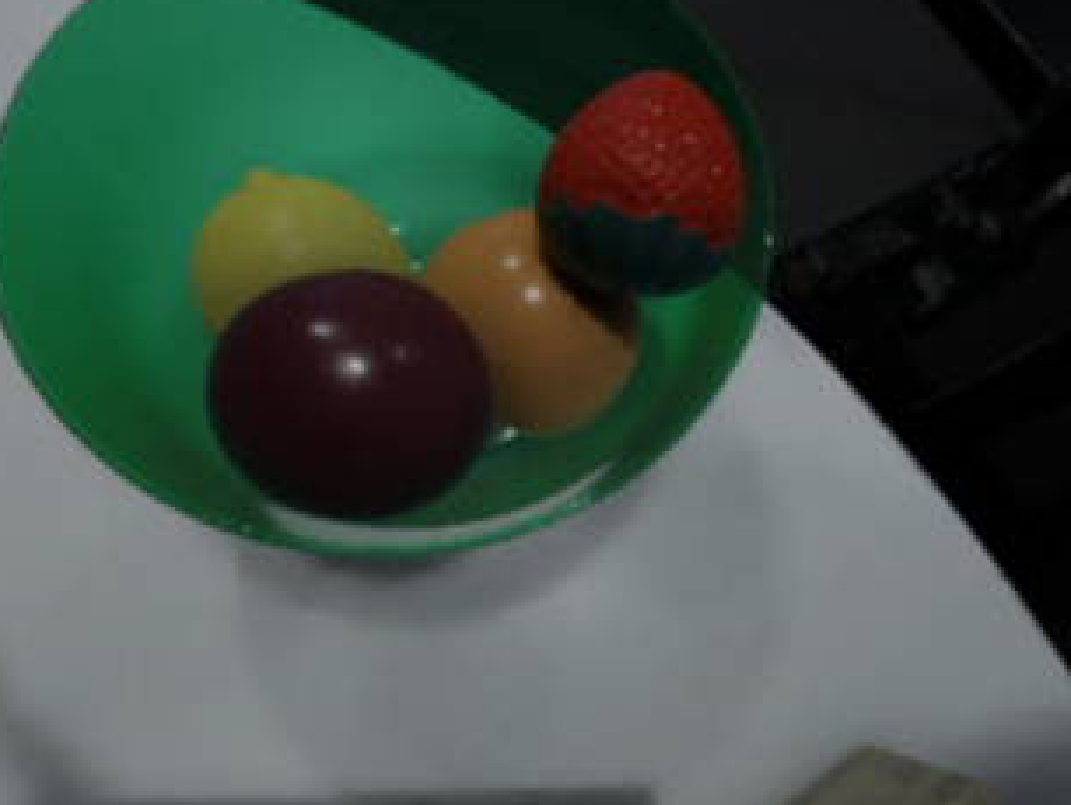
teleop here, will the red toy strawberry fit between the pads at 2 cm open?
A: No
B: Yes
A
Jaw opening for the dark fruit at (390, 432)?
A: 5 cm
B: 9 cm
A
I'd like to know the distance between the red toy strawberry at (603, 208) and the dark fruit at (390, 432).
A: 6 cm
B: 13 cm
A
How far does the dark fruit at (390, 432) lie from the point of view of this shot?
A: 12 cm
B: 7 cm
A
